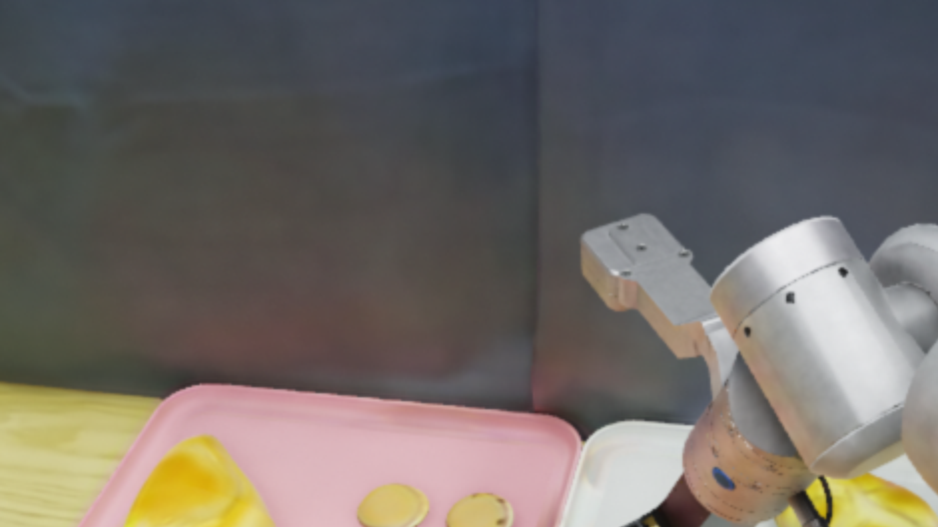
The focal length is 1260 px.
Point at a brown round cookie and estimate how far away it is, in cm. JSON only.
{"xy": [394, 508], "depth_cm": 80.2}
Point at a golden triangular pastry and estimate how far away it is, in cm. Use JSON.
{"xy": [182, 510], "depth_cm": 76.8}
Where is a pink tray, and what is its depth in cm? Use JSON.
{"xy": [340, 460], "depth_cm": 85.2}
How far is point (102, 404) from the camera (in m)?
0.919
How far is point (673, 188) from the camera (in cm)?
70.3
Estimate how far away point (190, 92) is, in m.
0.740
